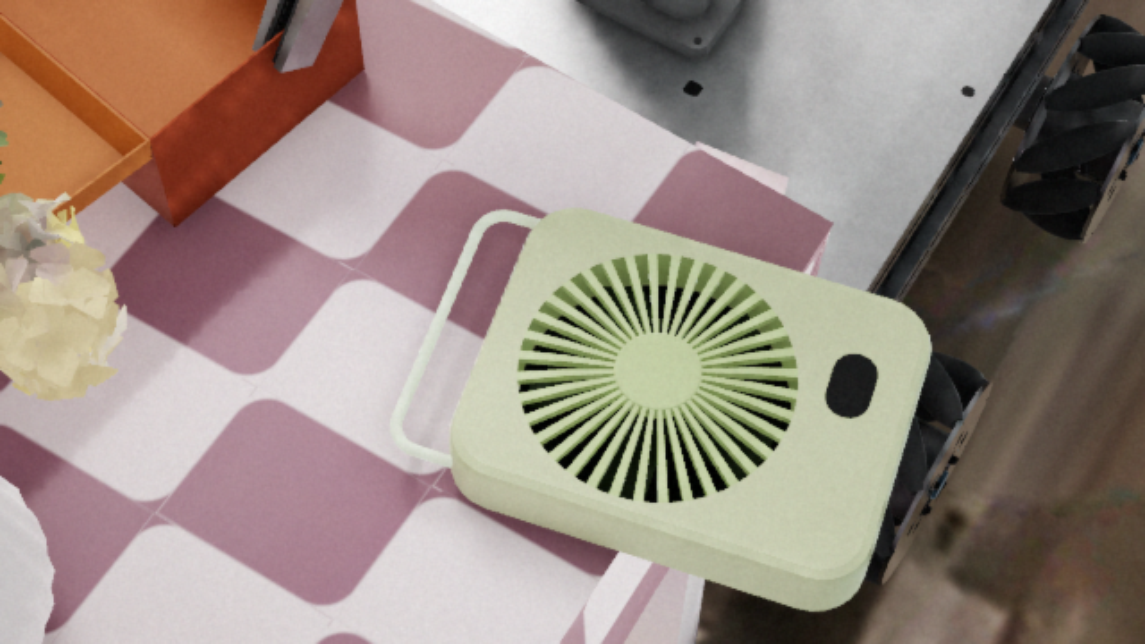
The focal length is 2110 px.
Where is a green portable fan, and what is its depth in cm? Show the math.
Location: (703, 362)
Edge pixels: (611, 549), (708, 245)
Apparent size = √((708 - 611)² + (549 - 245)²) = 319 px
True size ≈ 13.6 cm
Distance from the camera = focal length × true size / apparent size = 2110 × 13.6 / 319 = 90.0 cm
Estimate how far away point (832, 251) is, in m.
1.43
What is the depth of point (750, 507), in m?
0.83
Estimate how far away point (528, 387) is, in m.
0.88
